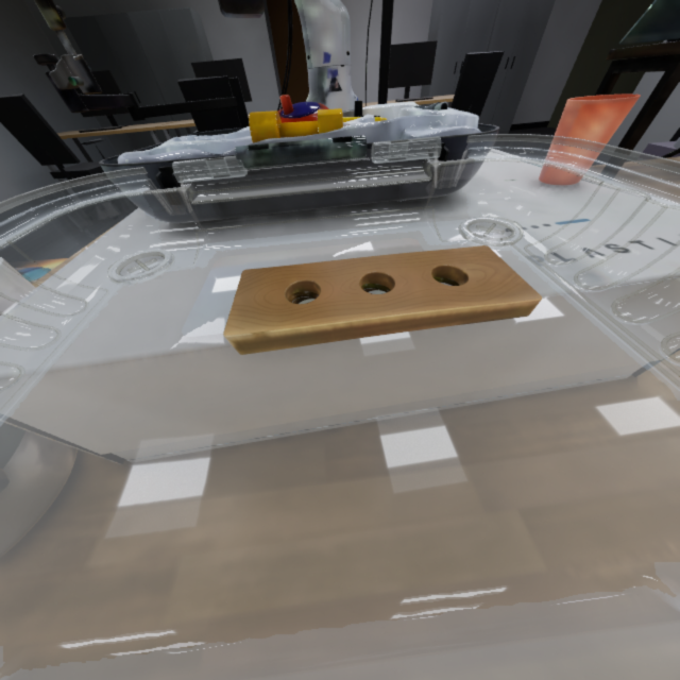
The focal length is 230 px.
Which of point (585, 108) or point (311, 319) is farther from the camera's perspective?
point (585, 108)

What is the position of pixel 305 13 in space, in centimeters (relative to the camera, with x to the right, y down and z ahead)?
(-7.6, -71.6, 51.0)

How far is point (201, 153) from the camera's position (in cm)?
15.8

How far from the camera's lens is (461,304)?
0.08 metres

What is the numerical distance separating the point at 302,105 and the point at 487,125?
0.15 meters

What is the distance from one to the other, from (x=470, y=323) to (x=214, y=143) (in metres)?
0.23

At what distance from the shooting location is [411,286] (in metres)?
0.09

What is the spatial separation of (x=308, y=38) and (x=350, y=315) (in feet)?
2.71

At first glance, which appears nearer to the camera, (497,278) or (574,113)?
(497,278)

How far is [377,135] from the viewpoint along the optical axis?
0.16 metres

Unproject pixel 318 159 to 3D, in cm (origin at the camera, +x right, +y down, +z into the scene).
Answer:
(-1.3, -11.0, 14.3)

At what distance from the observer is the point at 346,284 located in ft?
0.31

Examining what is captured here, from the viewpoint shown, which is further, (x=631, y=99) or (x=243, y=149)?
(x=631, y=99)

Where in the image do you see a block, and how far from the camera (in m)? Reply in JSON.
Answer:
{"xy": [419, 298], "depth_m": 0.087}

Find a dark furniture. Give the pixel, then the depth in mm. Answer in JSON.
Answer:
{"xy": [668, 81], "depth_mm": 413}

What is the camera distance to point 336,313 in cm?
8.4

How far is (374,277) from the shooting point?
10.2 centimetres

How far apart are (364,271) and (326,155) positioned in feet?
0.31

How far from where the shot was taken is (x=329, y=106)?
0.60 meters
